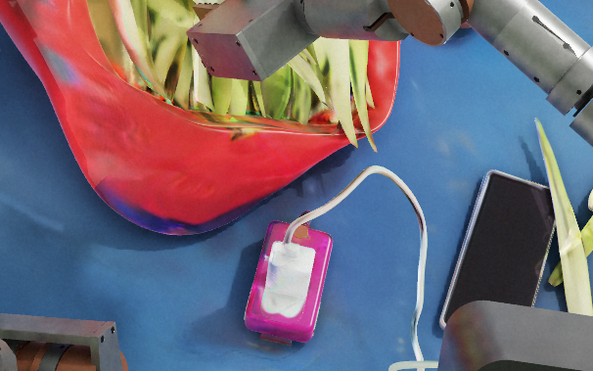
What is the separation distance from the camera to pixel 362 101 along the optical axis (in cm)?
126.6

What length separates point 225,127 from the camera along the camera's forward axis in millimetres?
1194

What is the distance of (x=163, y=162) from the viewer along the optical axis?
3.912 ft

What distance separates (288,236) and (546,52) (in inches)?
11.12

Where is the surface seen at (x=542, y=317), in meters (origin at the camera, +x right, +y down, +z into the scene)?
(0.085, 0.046, 0.471)

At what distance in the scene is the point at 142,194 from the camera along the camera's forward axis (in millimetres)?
1206

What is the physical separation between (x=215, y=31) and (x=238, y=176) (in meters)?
0.183

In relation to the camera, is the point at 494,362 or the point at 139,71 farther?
the point at 139,71

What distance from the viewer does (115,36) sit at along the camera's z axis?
1.242 m

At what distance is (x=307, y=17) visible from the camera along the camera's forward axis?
1.048 meters

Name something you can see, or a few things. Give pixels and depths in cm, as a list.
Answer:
- red plastic bag (130, 133): 118.8 cm

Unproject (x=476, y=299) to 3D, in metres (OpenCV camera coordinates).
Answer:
(0.161, 0.102, 1.228)

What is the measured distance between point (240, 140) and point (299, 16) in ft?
0.568

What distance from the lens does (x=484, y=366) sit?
0.416 metres

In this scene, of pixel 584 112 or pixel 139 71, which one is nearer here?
pixel 584 112

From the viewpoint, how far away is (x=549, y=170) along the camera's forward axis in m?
1.287

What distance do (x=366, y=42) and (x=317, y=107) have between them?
0.083 metres
